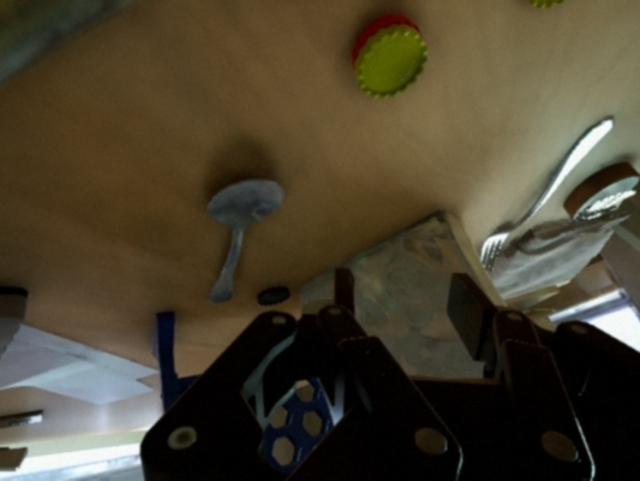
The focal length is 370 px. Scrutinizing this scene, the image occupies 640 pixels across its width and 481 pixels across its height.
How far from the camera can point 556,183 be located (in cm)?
30.6

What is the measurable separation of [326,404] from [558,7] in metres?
0.36

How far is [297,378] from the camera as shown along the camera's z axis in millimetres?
119

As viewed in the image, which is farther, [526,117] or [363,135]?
[526,117]

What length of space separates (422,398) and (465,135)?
195 millimetres

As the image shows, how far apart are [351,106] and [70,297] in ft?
0.78

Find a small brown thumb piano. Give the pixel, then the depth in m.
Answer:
(604, 182), 0.316 m

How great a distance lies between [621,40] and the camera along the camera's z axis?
0.640 ft

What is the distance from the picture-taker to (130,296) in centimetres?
28.8

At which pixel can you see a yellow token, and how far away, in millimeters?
(378, 65), 157 millimeters

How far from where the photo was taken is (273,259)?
29.9cm

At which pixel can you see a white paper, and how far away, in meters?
(79,374), 0.393 meters

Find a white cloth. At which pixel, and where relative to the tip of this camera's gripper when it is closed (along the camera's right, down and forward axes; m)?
(549, 255), offset (0.240, -0.004, 0.260)

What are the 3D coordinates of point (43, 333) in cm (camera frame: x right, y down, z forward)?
(-21.8, 7.4, 29.8)

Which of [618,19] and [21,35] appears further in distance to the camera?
[618,19]

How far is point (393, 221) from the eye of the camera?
301 mm

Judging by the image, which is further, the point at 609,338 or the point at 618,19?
the point at 618,19

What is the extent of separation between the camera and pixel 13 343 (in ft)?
0.97

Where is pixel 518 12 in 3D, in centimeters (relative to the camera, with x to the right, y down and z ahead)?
(9.1, -10.4, 16.4)

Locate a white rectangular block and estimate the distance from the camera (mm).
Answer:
[437, 350], 270 mm

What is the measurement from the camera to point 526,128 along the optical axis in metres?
0.24

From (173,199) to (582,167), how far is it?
0.33 m
